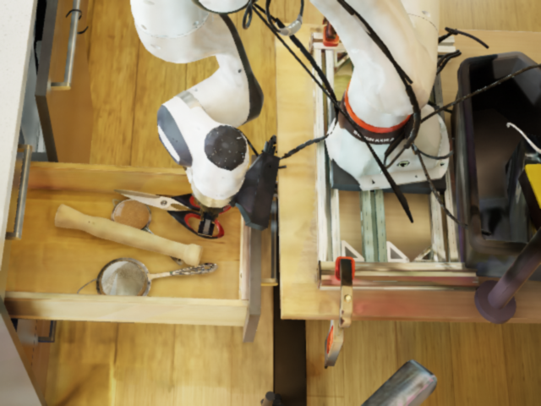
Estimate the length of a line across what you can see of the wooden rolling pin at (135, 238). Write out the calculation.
True size ≈ 27.8 cm
Opposite edges: (55, 214), (200, 258)
Size in pixels = √((200 − 55)² + (258 − 214)²) = 152 px
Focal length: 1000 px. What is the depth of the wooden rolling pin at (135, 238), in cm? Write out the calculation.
Depth = focal length × true size ÷ size in pixels = 1000 × 27.8 ÷ 152 = 182.9 cm
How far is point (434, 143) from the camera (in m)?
1.72
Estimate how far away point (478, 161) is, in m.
1.83
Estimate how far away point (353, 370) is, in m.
2.43
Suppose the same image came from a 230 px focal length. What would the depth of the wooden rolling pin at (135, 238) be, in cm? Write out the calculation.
Depth = focal length × true size ÷ size in pixels = 230 × 27.8 ÷ 152 = 42.1 cm
